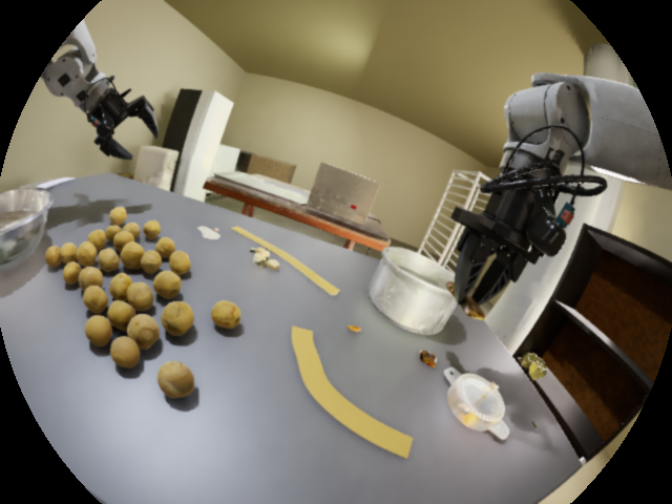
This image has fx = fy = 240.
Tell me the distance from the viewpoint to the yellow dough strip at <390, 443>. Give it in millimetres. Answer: 169 mm
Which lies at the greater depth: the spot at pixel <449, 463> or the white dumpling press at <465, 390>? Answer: the white dumpling press at <465, 390>
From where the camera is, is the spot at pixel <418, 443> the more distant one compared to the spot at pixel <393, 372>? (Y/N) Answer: N
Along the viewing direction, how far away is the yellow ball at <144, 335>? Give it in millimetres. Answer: 155 mm
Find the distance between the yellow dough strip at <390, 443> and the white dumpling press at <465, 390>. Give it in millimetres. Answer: 151 mm
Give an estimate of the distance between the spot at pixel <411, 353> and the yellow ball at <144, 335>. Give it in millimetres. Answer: 336 mm
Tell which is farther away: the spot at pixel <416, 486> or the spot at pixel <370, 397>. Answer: the spot at pixel <370, 397>
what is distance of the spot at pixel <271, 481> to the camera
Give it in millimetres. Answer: 111 mm
